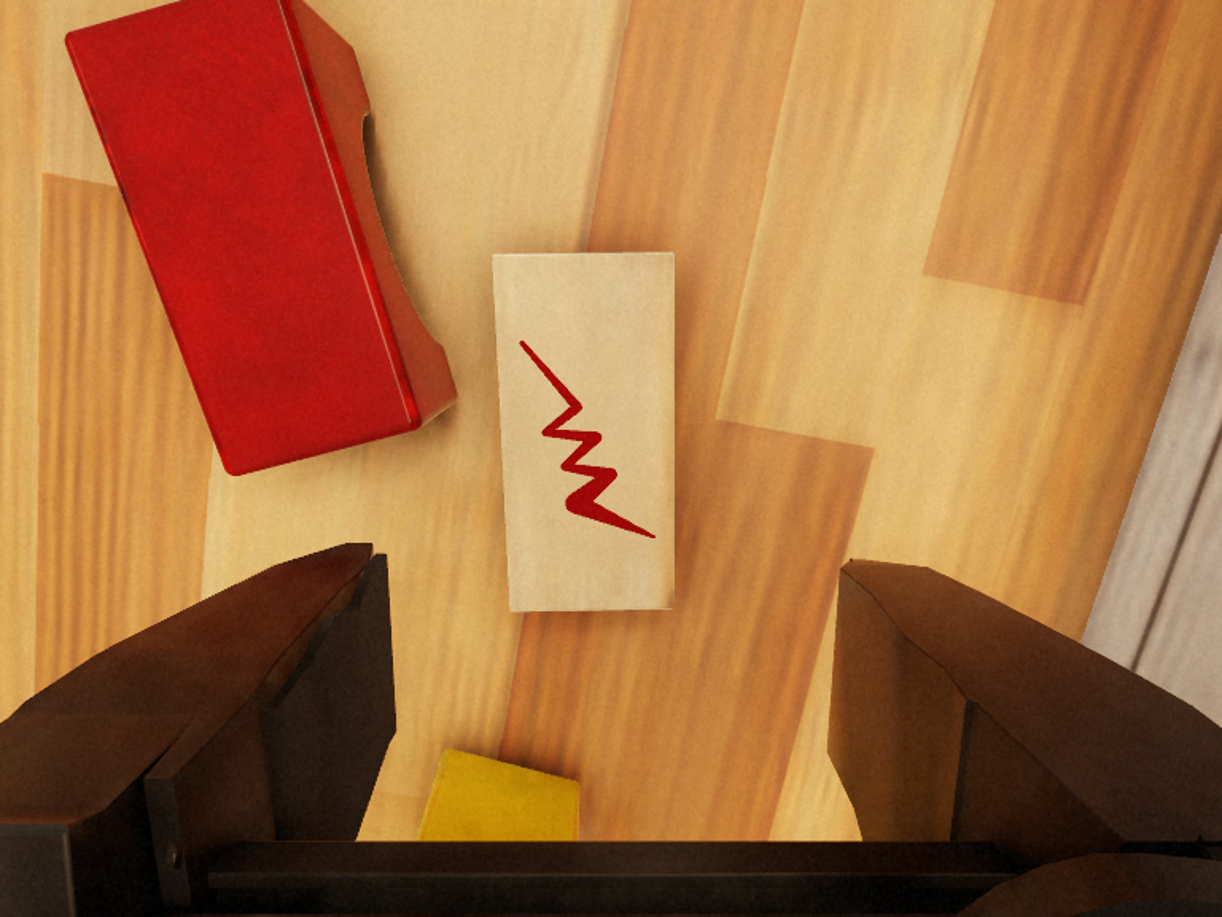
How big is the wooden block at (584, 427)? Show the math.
True size: about 5.9 cm
Edge pixels: (583, 253), (586, 611)
Size in the image = sqrt((586 - 583)^2 + (611 - 253)^2) = 358 px
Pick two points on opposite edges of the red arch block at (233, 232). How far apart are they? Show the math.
True size: about 3.1 cm
Edge pixels: (146, 259), (372, 191)
Size in the image = sqrt((372 - 146)^2 + (259 - 191)^2) = 236 px
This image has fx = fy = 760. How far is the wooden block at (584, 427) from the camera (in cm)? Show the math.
Depth = focal length * true size / size in the image = 760 * 5.9 / 358 = 12.5 cm
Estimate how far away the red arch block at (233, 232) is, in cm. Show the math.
Depth = focal length * true size / size in the image = 760 * 3.1 / 236 = 10.0 cm
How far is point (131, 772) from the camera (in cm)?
4.6
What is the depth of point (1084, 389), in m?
0.139
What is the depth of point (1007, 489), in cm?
14.3
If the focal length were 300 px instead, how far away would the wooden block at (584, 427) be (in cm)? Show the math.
Depth = focal length * true size / size in the image = 300 * 5.9 / 358 = 4.9 cm
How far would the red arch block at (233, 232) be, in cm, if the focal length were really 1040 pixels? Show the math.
Depth = focal length * true size / size in the image = 1040 * 3.1 / 236 = 13.7 cm
